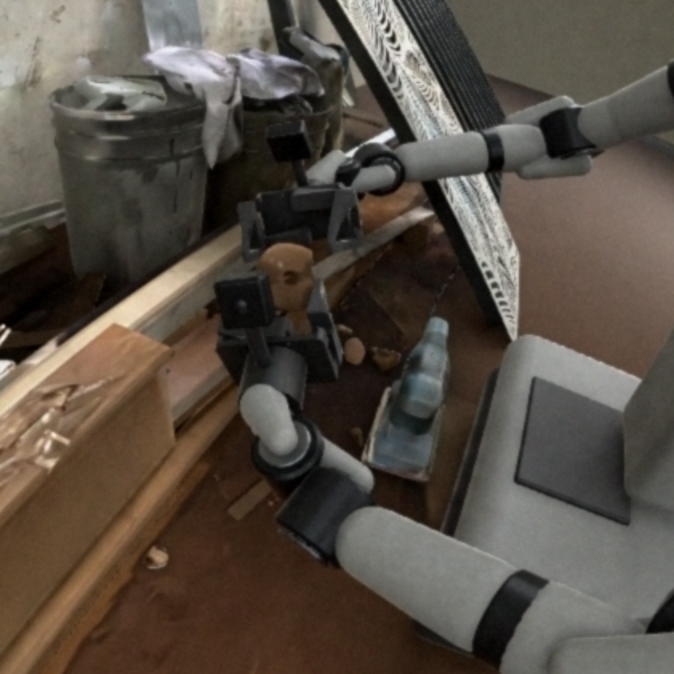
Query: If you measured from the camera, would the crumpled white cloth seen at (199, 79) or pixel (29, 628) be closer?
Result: pixel (29, 628)
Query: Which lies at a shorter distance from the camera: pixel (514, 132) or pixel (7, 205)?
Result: pixel (514, 132)
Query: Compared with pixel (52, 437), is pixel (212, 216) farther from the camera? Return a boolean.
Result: true
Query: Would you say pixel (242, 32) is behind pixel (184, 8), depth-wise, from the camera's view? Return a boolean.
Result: true
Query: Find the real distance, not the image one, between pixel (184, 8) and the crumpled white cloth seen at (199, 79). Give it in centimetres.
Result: approximately 46.4 centimetres
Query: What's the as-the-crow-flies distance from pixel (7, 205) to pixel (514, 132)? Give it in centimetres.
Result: approximately 100.7 centimetres
